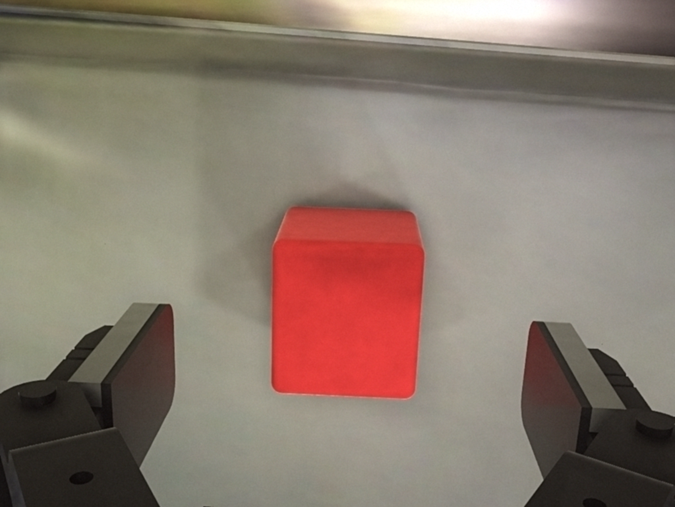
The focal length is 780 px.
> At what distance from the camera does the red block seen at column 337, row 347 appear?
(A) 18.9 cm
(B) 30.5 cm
A
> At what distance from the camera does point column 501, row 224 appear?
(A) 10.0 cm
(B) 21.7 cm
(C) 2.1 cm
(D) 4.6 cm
B
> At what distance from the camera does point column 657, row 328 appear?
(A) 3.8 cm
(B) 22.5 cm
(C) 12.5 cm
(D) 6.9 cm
B
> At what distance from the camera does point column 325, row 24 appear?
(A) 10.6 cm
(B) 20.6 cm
B
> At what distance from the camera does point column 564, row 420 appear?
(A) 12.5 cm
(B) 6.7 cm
A
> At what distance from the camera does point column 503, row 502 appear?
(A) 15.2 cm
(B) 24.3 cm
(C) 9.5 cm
B
